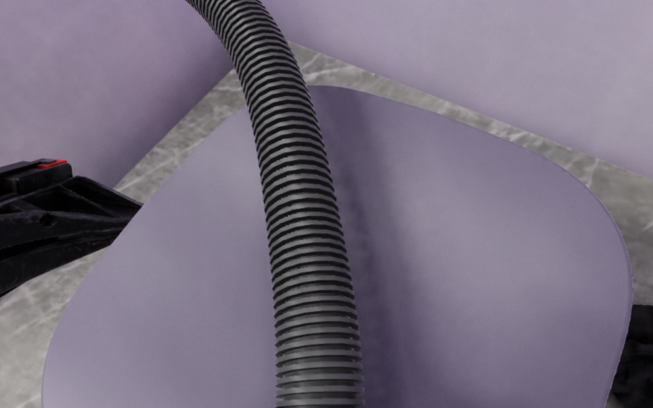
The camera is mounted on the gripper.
how far the dark grey ribbed tube near <276, 82> from the spot at <380, 263>
8.0 cm.
Depth to the dark grey ribbed tube near <276, 82>, please.
16.7 cm.
From where the camera sits, does the spot at <380, 263> lie nearer than the spot at <388, 53>?
Yes.
Tell which is farther away: the spot at <462, 162> or the spot at <337, 35>.
The spot at <337, 35>.
